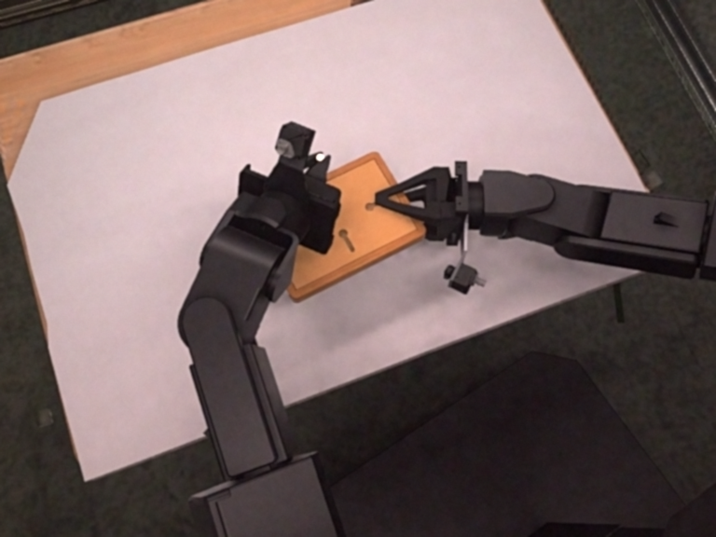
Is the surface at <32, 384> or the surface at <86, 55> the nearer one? the surface at <86, 55>
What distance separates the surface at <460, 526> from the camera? about 126 centimetres
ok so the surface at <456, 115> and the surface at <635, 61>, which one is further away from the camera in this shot the surface at <635, 61>
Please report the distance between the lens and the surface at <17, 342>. about 159 centimetres
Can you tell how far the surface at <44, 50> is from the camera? about 101 centimetres
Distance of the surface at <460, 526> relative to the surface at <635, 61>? about 131 centimetres
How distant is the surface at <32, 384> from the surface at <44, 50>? about 83 centimetres
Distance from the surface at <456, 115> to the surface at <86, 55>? about 53 centimetres
